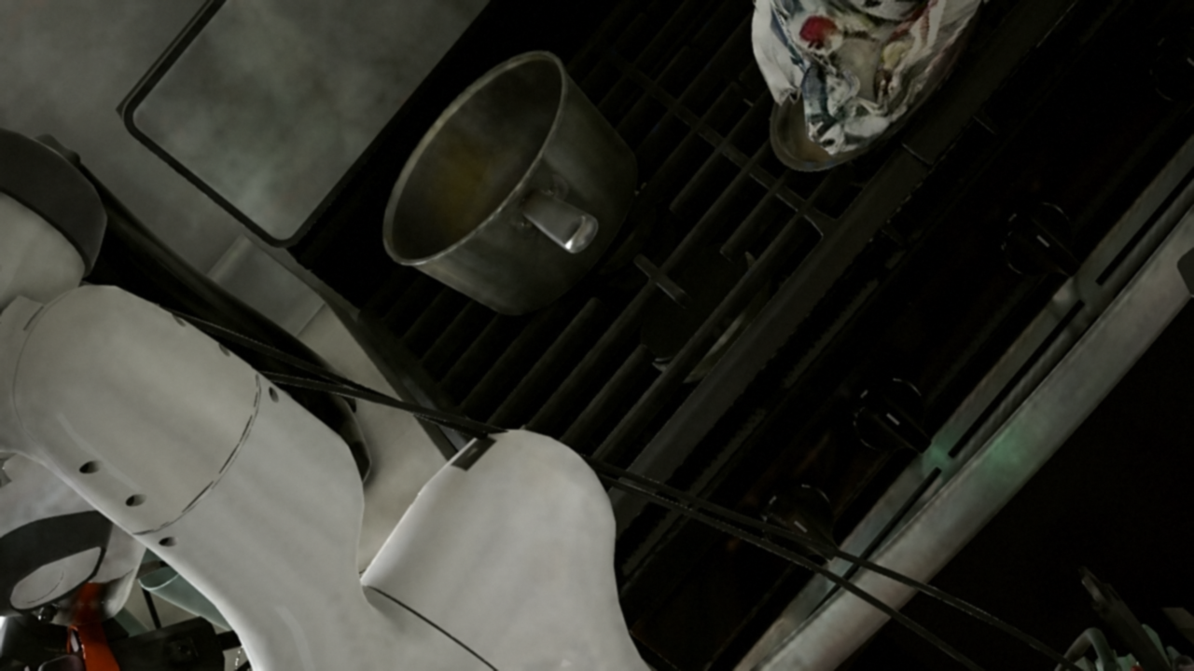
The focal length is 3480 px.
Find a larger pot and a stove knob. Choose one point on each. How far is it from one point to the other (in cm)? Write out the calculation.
Larger pot: at (518, 220), depth ≈ 251.1 cm
Stove knob: at (893, 400), depth ≈ 235.8 cm
Difference across the image ≈ 28.7 cm
Depth difference = 251.1 - 235.8 = 15.3 cm
Distance = √(difference across the image² + depth difference²) = √(28.7² + 15.3²) = 32.5 cm
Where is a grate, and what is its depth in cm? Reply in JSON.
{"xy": [735, 362], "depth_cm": 234.0}
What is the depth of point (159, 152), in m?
2.743
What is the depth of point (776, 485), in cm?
237.4
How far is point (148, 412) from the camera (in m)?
1.778
